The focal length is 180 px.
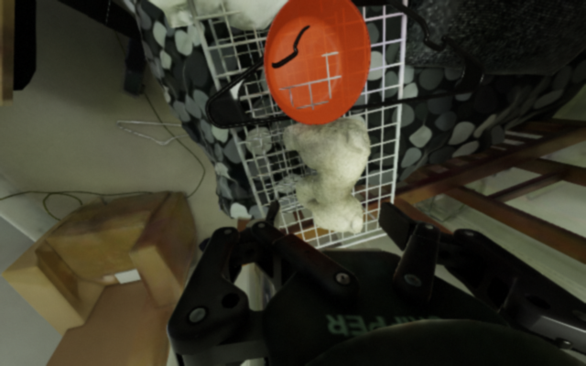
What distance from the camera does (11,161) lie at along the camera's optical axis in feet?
3.585

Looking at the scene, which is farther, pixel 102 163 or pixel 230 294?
pixel 102 163

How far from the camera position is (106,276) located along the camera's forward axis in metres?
1.077

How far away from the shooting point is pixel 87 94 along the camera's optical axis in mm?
1038

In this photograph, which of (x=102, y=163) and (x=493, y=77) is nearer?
(x=493, y=77)

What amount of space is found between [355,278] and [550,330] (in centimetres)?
6.2

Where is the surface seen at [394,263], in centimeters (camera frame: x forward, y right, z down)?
(8.3, 4.6, 3.7)

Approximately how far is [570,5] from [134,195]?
2.163 metres

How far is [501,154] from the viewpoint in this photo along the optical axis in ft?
2.494

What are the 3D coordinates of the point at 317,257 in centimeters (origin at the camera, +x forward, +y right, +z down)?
(7.6, 1.0, 3.1)

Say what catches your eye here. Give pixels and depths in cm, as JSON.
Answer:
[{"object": "wire shelf", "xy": [331, 242], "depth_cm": 37.3}, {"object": "white toy", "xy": [330, 195], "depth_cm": 23.0}, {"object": "orange-red bowl", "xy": [352, 61], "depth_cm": 22.0}, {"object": "white rectangle", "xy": [128, 276], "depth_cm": 109.7}, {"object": "black hanger", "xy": [472, 80], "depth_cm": 28.4}]

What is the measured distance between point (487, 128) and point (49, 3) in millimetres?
2080

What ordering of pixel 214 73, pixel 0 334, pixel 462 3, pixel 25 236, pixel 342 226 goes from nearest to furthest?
pixel 214 73
pixel 342 226
pixel 462 3
pixel 0 334
pixel 25 236

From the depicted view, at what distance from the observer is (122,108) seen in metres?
1.100

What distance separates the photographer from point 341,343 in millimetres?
37

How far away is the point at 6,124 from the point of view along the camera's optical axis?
1018mm

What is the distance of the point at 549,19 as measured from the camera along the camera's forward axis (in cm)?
49.4

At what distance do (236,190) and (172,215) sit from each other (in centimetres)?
65.2
